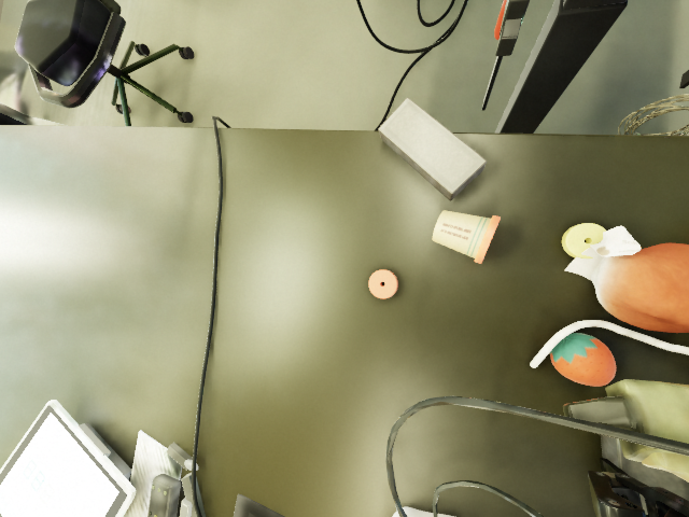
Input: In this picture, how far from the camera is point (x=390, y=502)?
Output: Approx. 0.317 meters
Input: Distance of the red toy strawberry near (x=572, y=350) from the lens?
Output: Approx. 0.237 meters
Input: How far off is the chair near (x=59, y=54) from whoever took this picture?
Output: Approx. 1.077 meters
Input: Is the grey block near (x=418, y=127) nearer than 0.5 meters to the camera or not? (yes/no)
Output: Yes
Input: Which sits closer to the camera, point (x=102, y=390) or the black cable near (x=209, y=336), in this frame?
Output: The black cable near (x=209, y=336)
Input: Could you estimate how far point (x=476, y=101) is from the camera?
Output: Approx. 0.985 meters
